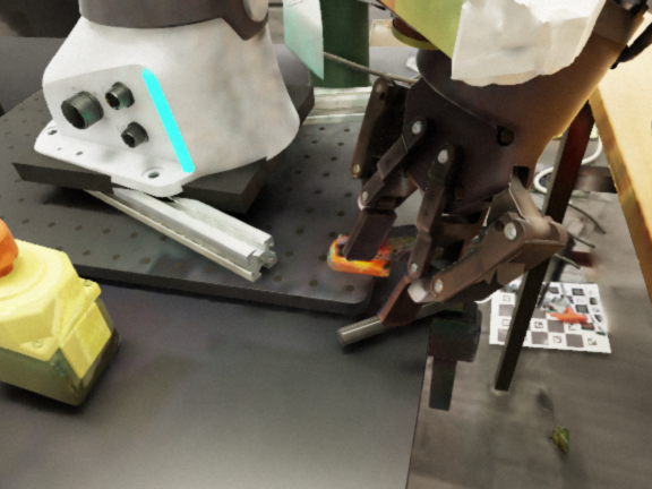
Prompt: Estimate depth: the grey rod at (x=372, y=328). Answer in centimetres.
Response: 31.4 cm.

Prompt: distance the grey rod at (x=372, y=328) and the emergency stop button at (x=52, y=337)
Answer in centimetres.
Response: 18.0 cm.

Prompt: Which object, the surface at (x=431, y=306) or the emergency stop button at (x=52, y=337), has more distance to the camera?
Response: The surface at (x=431, y=306).

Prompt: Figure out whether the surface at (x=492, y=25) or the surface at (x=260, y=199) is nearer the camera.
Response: The surface at (x=492, y=25).

